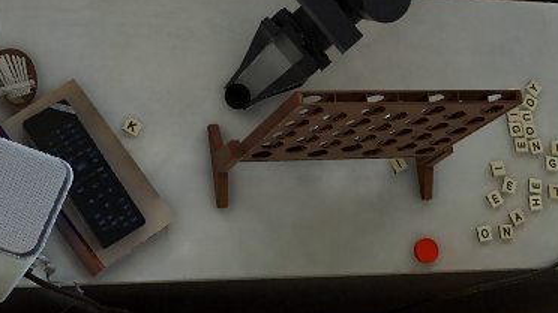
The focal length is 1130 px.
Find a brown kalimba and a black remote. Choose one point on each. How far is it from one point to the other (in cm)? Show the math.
Brown kalimba: at (14, 81), depth ≈ 122.3 cm
Black remote: at (95, 198), depth ≈ 120.0 cm
Offset across the image ≈ 15.8 cm
Depth offset = 122.3 − 120.0 = 2.3 cm
Distance = √(offset across the image² + depth offset²) = √(15.8² + 2.3²) = 16.0 cm
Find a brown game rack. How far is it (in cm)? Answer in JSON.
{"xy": [347, 105], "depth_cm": 110.4}
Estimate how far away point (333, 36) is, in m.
1.187
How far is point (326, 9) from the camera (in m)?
1.185
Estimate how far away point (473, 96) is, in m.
1.163
